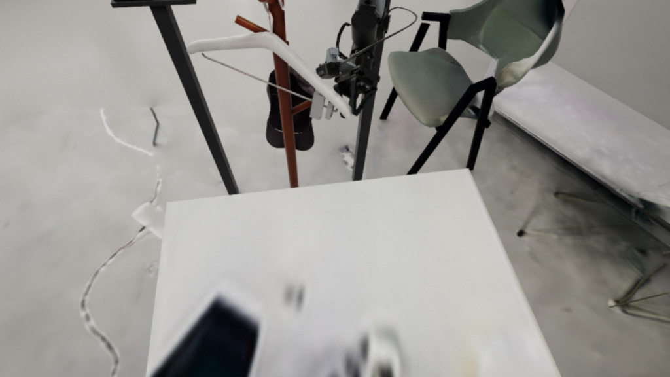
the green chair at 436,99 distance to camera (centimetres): 154.6
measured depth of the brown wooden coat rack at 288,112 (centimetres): 96.2
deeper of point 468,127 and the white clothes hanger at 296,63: point 468,127
